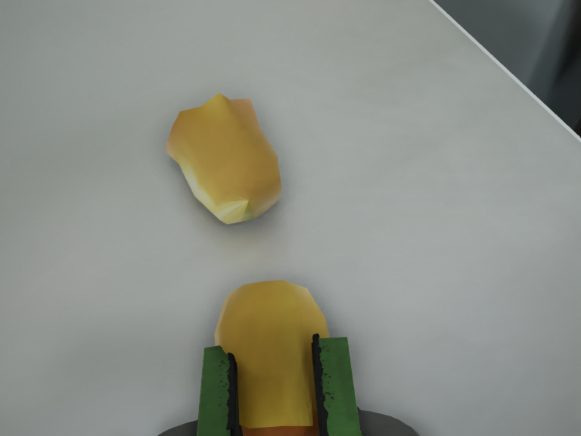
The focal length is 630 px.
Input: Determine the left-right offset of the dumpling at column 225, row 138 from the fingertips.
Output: left by 1.4 centimeters
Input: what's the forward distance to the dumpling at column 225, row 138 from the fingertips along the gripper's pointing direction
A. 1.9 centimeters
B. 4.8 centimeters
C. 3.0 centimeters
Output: B
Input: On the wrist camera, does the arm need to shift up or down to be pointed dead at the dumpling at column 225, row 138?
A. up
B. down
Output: A
